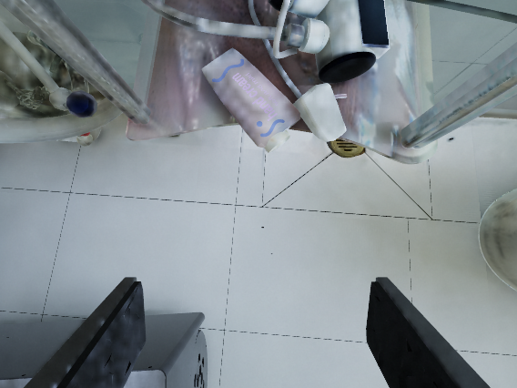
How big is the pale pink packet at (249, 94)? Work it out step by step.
Actual size ≈ 13.4 cm
Opposite edges: (217, 57), (287, 139)
Size in pixels = √((287 - 217)² + (139 - 57)²) = 108 px
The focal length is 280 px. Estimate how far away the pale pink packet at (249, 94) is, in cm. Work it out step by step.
Distance from the camera = focal length × actual size / size in pixels = 280 × 13.4 / 108 = 34.7 cm
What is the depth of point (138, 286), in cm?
9.3
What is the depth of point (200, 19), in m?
0.297
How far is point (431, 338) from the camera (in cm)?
6.9
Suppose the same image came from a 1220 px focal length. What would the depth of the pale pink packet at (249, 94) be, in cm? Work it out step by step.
Distance from the camera = focal length × actual size / size in pixels = 1220 × 13.4 / 108 = 151.4 cm
